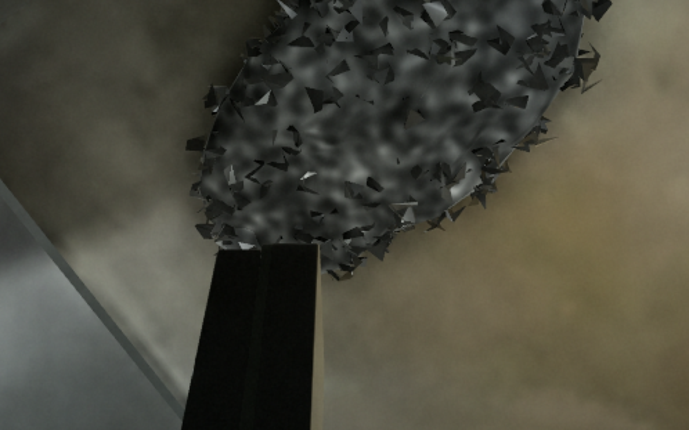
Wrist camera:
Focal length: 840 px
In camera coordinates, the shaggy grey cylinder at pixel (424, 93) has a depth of 15.7 centimeters.
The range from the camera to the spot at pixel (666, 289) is 18.6 centimeters.
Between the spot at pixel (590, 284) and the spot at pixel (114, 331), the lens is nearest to the spot at pixel (590, 284).
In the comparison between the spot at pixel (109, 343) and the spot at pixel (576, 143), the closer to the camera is the spot at pixel (576, 143).
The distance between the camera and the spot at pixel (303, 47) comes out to 16.0 centimeters.
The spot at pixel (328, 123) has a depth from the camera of 16.1 centimeters.
